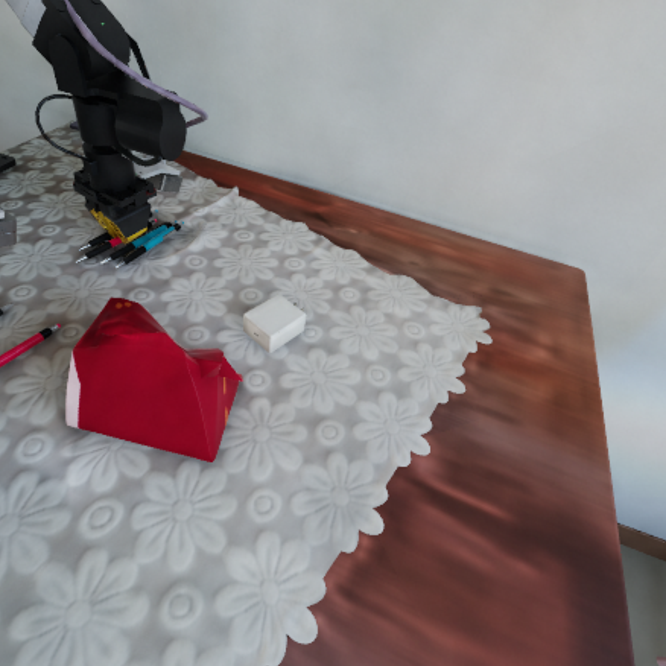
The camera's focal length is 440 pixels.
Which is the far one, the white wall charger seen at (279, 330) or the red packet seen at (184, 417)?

The white wall charger is farther.

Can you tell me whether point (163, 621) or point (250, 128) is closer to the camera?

Point (163, 621), it seems.

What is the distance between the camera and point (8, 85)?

It's roughly 869 mm from the lens.

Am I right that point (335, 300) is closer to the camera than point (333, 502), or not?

no

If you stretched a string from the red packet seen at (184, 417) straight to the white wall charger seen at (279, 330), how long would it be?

I'd say 151 mm.

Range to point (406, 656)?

It's about 347 mm away.

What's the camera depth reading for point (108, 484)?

I'd estimate 381 mm.

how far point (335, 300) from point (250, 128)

That's roughly 410 mm.

